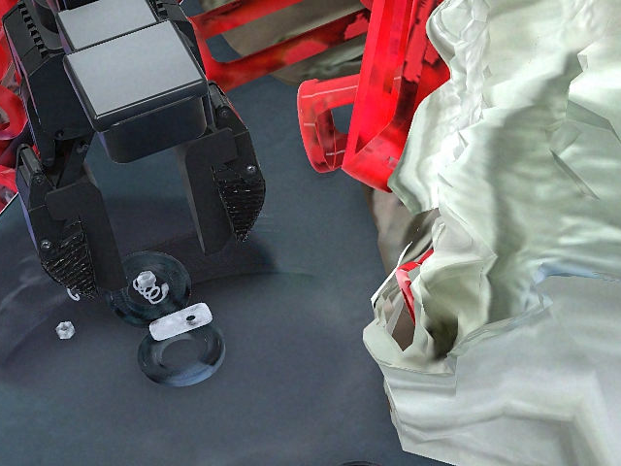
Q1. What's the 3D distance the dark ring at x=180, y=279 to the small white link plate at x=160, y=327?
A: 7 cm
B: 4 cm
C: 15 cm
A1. B

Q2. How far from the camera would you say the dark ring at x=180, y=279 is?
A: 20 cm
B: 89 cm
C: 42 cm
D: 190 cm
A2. B

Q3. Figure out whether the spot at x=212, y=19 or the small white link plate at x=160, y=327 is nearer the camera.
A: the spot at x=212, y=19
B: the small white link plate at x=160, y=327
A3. B

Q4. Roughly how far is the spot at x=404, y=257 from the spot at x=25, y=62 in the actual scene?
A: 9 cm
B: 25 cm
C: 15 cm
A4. B

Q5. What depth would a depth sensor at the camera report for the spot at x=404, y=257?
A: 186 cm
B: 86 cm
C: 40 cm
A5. B

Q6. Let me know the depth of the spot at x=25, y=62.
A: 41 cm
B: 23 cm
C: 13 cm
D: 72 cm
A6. D

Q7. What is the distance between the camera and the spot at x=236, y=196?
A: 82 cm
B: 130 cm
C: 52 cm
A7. A

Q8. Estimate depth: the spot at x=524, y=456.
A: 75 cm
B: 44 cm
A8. A

